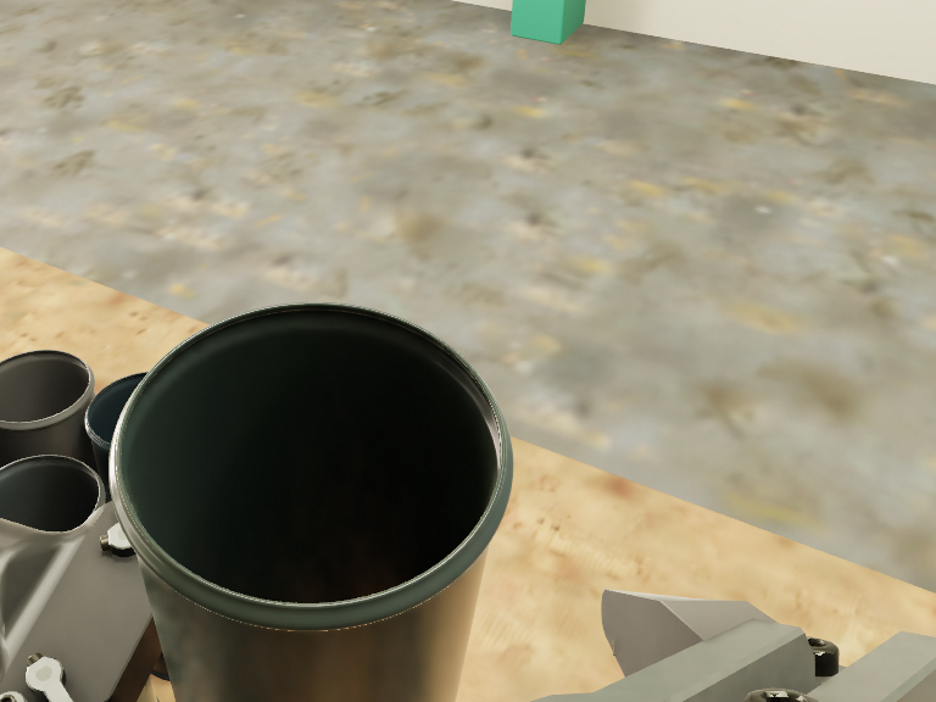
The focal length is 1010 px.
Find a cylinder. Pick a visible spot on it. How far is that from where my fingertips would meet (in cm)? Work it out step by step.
Where the fingertips would meet: at (297, 590), depth ≈ 18.7 cm
Cylinder: at (297, 486), depth ≈ 30.6 cm
Forward = object depth - fingertip depth = 30.6 - 18.7 = 11.9 cm
Right of the fingertips ≈ -0.4 cm
Down from the fingertips ≈ -0.3 cm
Distance = √(forward² + right² + down²) = √(11.9² + (-0.4)² + (-0.3)²) = 11.9 cm
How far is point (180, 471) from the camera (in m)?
0.267
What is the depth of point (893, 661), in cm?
8.9
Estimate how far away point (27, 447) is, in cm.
72.9
